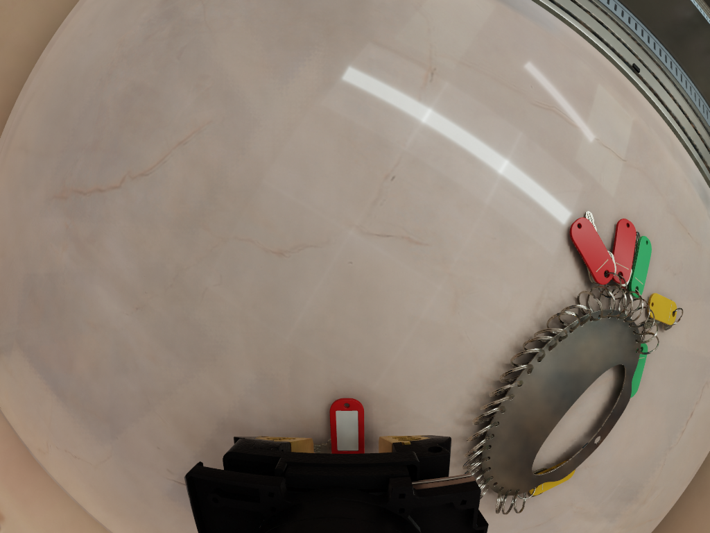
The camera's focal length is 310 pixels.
### What's the camera's distance to the grey keyring at (513, 439)?
170 mm

### Tell me the distance between the camera and pixel (48, 142).
176 mm

### Quick one: depth of the yellow key tag at (661, 311)?
170 mm

